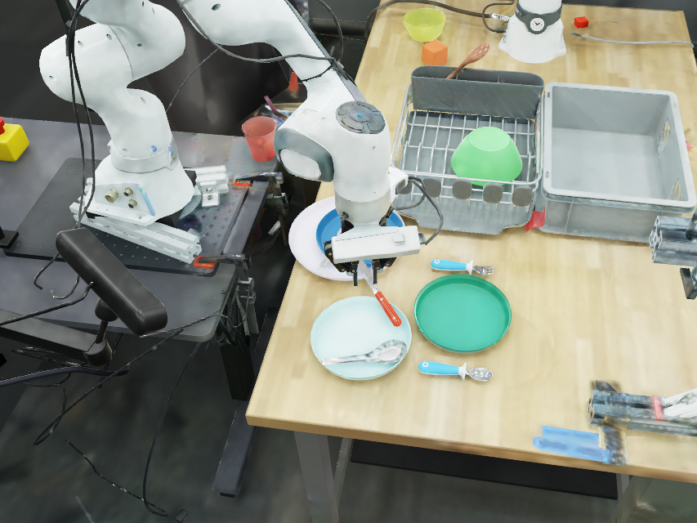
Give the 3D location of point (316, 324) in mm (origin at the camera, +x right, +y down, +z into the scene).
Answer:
(-59, 119, 1324)

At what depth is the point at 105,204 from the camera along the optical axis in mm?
1467

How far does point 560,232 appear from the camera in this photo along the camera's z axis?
4.795 feet

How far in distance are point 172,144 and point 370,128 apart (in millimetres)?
555

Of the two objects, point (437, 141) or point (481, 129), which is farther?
point (437, 141)

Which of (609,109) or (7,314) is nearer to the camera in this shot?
(7,314)

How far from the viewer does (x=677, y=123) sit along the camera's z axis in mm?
1519

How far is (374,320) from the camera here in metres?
1.34

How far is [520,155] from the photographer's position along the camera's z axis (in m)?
1.58

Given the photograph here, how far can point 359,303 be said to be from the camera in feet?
4.47

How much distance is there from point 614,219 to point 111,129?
999 millimetres

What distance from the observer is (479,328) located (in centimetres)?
131.6

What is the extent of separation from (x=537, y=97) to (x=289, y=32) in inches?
30.43

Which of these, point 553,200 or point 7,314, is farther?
point 553,200

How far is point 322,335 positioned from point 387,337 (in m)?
0.12

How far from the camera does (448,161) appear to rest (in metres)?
1.61

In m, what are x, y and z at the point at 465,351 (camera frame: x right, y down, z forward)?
(0.211, 0.163, 1.265)
